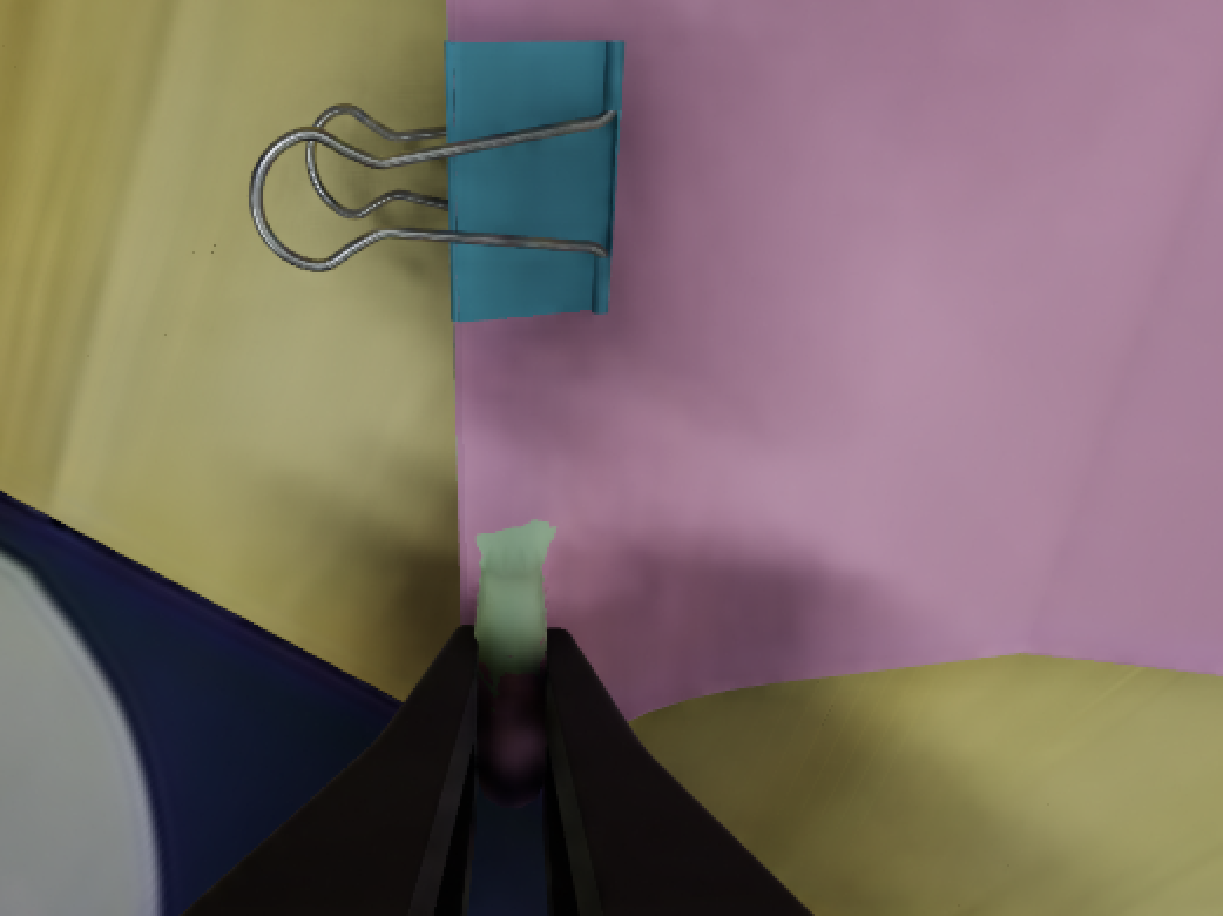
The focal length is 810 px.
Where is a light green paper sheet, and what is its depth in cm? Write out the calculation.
Pixel: (517, 567)
Endpoints: (512, 673), (516, 526)
Size in pixels = sqrt((516 - 512)**2 + (673 - 526)**2) = 147 px
True size ~ 1.9 cm
Depth = focal length * true size / size in pixels = 810 * 1.9 / 147 = 10.5 cm
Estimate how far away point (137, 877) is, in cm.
14.0
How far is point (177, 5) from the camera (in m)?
0.134
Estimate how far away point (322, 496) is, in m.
0.173
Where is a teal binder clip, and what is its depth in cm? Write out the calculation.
Pixel: (512, 132)
Endpoints: (251, 180), (617, 180)
Size in pixels = 617 - 251 = 366 px
True size ~ 4.3 cm
Depth = focal length * true size / size in pixels = 810 * 4.3 / 366 = 9.5 cm
